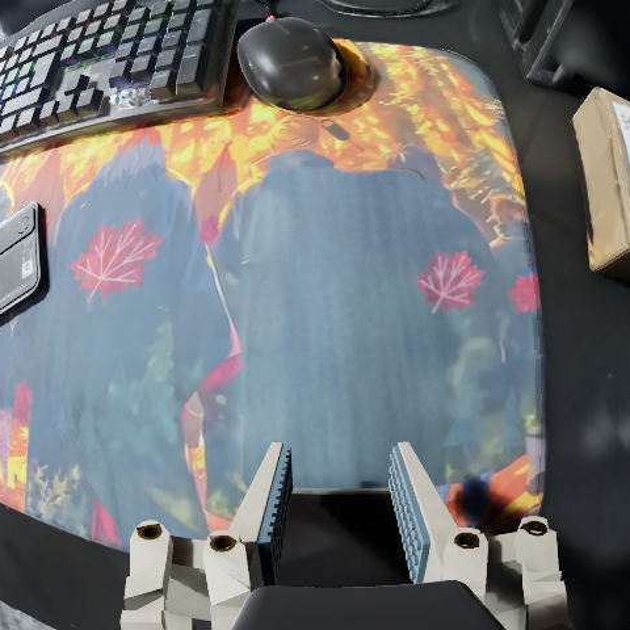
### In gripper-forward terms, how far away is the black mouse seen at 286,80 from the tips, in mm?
About 85 mm.

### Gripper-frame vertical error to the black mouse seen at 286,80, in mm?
187 mm up.

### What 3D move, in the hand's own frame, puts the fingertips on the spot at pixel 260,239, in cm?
4.1 cm to the left / 8.8 cm up / 6.8 cm forward.

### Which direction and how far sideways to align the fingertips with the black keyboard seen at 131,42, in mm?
146 mm to the left.

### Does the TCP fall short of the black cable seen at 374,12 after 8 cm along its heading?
Yes.

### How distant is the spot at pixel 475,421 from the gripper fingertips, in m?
About 0.073 m.

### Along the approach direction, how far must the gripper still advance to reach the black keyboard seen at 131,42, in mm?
About 92 mm.

